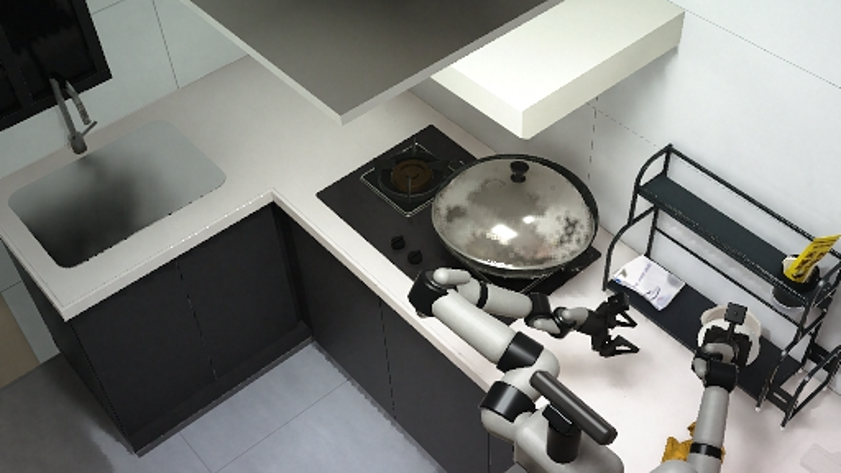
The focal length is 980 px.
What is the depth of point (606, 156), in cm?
258.9
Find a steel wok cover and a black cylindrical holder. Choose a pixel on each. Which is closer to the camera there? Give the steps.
Steel wok cover: pixel (554, 219), depth ≈ 238.9 cm
Black cylindrical holder: pixel (787, 304), depth ≈ 216.8 cm
Comparison: 216.8 < 238.9
Closer: black cylindrical holder
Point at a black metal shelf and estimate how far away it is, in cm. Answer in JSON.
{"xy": [769, 363], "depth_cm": 237.5}
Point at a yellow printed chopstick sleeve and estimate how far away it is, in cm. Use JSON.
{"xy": [808, 253], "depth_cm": 202.7}
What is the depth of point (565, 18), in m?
2.112
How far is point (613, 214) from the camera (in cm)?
269.6
